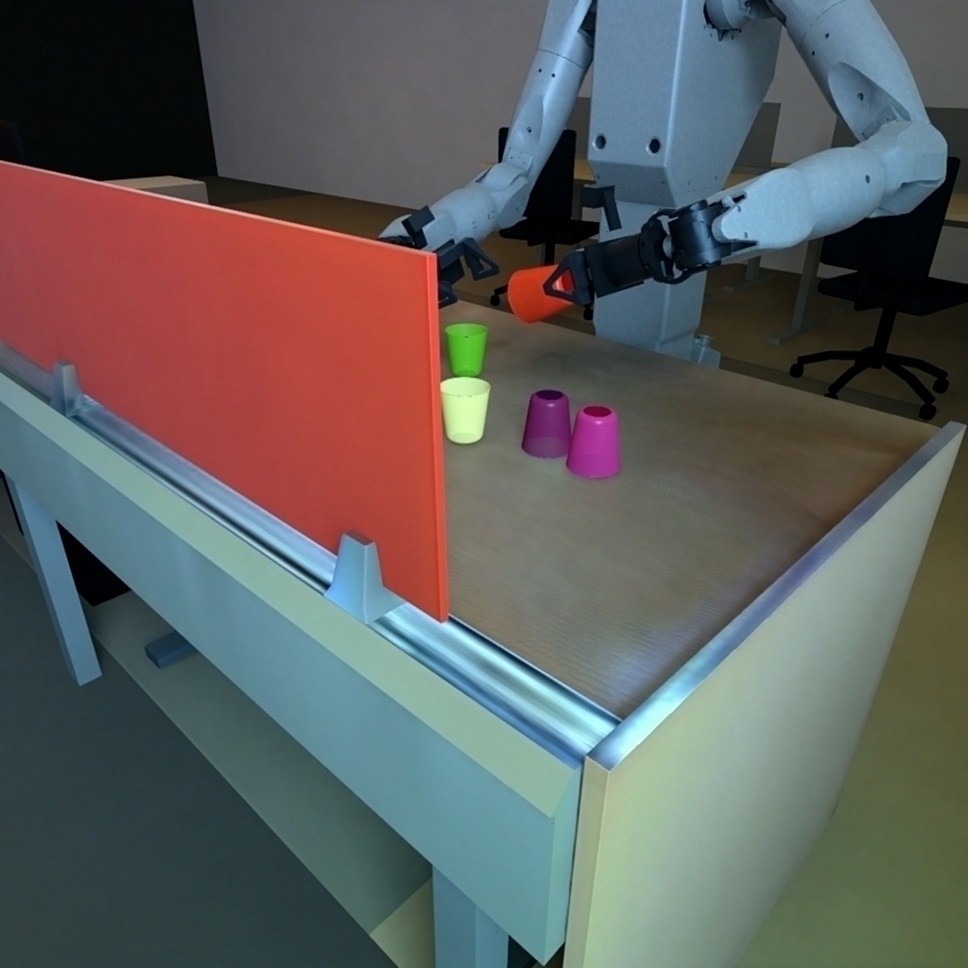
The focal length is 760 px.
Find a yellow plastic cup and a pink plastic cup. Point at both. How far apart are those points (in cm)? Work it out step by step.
Yellow plastic cup: pixel (457, 404), depth: about 110.5 cm
Pink plastic cup: pixel (597, 423), depth: about 102.6 cm
Gap across the image: about 19.7 cm
Depth gap = 110.5 - 102.6 = 7.9 cm
Distance = sqrt(gap across the image^2 + depth gap^2) = sqrt(19.7^2 + 7.9^2) = 21.2 cm
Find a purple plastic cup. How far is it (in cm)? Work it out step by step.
Pixel: (544, 424)
Opposite edges: (543, 458), (555, 390)
Apparent size = sqrt((555 - 543)^2 + (458 - 390)^2) = 69 px
Actual size: about 10.1 cm
Distance from the camera = focal length * actual size / apparent size = 760 * 10.1 / 69 = 111.2 cm
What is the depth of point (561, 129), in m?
1.576
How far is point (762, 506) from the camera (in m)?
0.990
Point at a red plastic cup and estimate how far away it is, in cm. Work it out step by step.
Pixel: (532, 305)
Opposite edges: (527, 269), (546, 316)
Apparent size = sqrt((546 - 527)^2 + (316 - 269)^2) = 51 px
Actual size: about 7.1 cm
Distance from the camera = focal length * actual size / apparent size = 760 * 7.1 / 51 = 105.8 cm
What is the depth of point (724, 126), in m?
1.469
